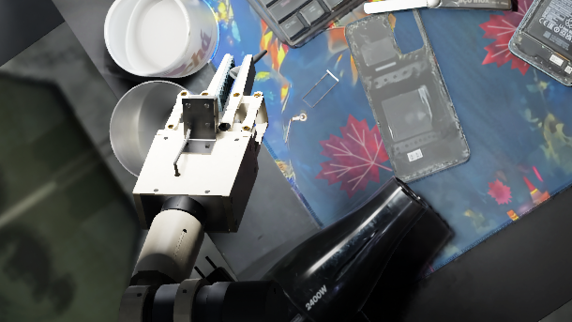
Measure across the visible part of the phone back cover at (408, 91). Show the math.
Real size ≈ 7.4 cm
Opposite edges: (369, 106), (443, 79)
Size in pixels = √((443 − 369)² + (106 − 79)²) = 79 px
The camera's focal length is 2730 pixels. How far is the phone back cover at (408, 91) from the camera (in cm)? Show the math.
Depth = focal length × real size / size in pixels = 2730 × 7.4 / 79 = 255.7 cm
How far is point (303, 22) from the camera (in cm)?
254.7
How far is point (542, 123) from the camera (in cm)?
251.8
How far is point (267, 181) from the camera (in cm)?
258.1
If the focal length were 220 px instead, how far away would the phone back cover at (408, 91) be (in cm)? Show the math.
Depth = focal length × real size / size in pixels = 220 × 7.4 / 79 = 20.6 cm
